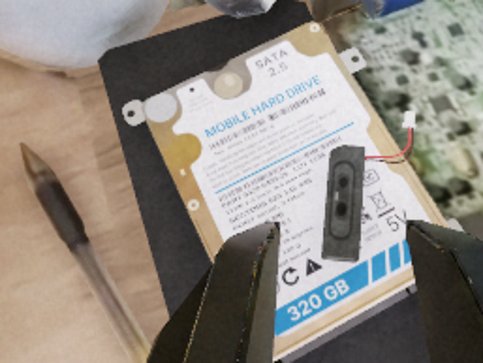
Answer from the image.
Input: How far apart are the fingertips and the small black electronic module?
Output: 1.0 inches
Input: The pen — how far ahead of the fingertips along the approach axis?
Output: 2.5 inches
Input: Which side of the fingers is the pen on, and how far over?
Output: left by 4.5 inches
